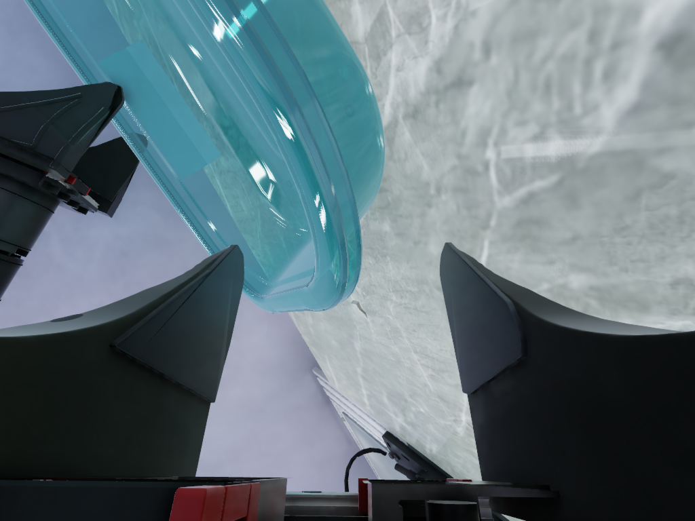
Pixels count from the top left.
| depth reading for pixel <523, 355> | 8.2 centimetres. |
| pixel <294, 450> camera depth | 66.6 centimetres. |
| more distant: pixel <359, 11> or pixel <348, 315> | Pixel <348, 315>. |
